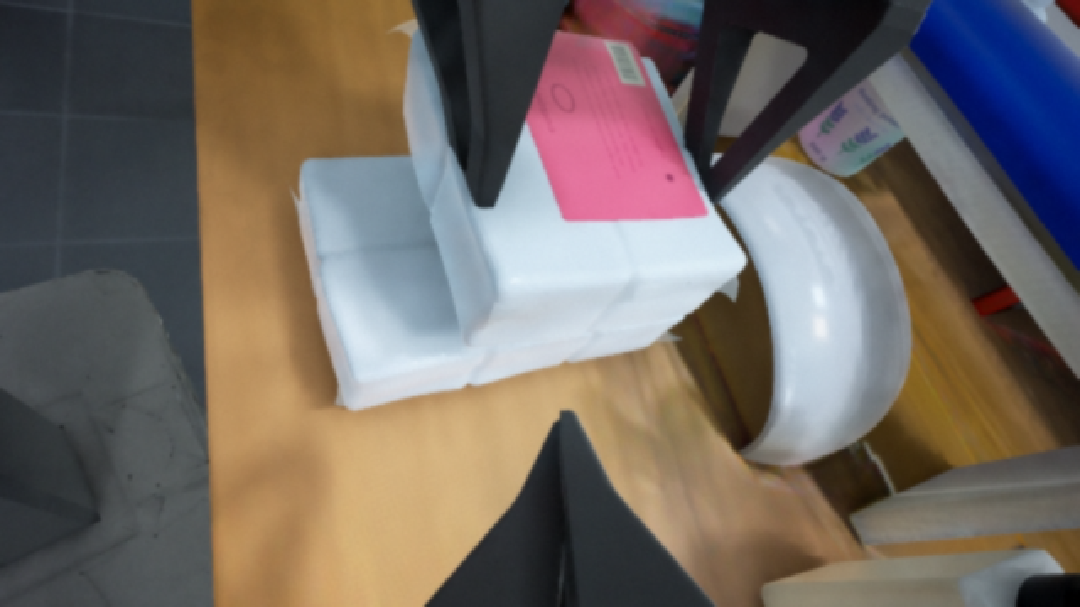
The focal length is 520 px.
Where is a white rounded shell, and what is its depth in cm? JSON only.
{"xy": [864, 302], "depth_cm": 23.8}
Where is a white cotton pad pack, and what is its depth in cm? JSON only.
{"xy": [604, 240], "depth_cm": 15.1}
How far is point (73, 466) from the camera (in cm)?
56.2
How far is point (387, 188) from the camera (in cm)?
20.8
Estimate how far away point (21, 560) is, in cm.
53.2
